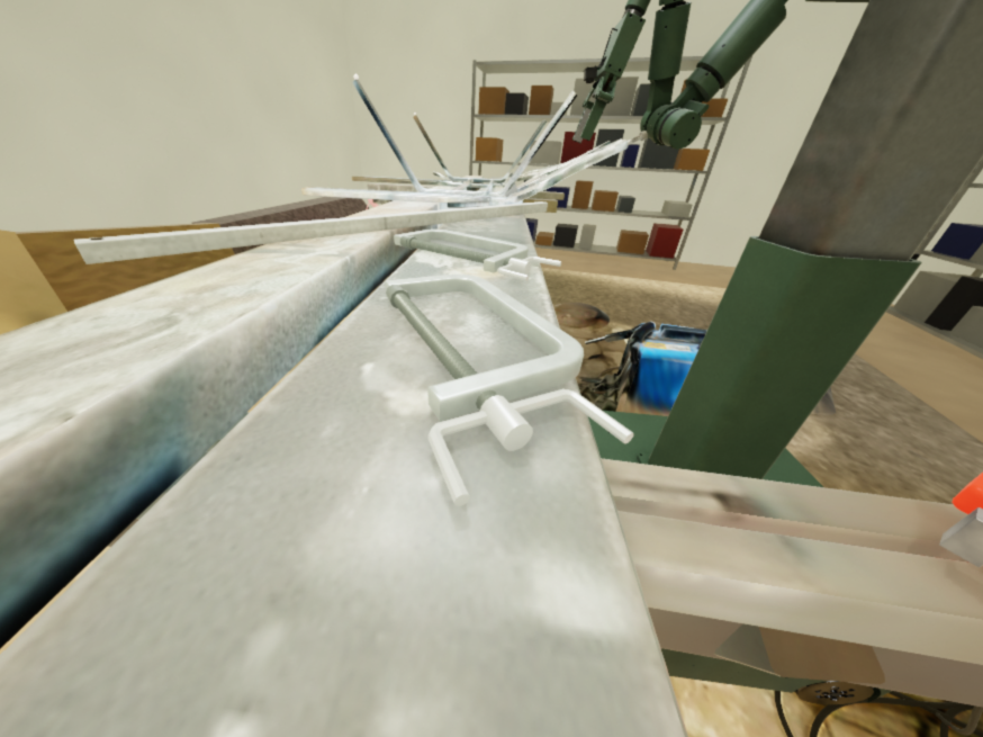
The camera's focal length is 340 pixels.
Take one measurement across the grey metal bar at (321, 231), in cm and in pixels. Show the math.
Physical span ≈ 40.9 cm
Opposite edges: (79, 252), (513, 215)
Span in the image = √((513 - 79)² + (252 - 215)²) = 436 px
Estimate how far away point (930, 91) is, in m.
0.359
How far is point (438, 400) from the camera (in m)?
0.092
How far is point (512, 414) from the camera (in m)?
0.086
